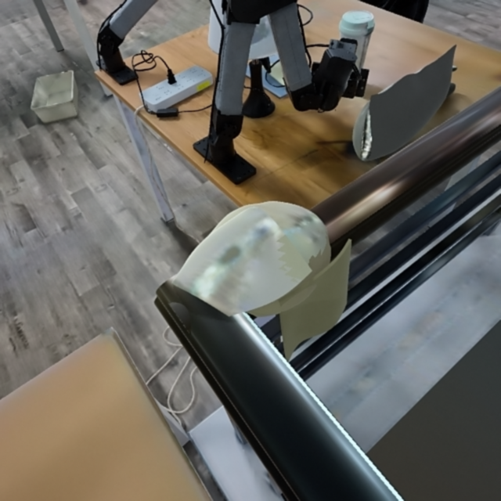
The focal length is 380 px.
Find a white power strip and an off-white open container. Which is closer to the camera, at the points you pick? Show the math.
White power strip: pixel (156, 96), depth: about 113.5 cm
Off-white open container: pixel (48, 106), depth: about 237.3 cm
Comparison: 113.5 < 237.3
Answer: white power strip
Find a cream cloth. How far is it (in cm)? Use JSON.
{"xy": [305, 288], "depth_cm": 48.0}
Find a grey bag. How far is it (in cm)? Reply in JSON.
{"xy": [400, 101], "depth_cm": 83.9}
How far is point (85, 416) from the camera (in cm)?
66.1
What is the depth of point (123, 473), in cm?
60.5
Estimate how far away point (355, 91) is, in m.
0.96
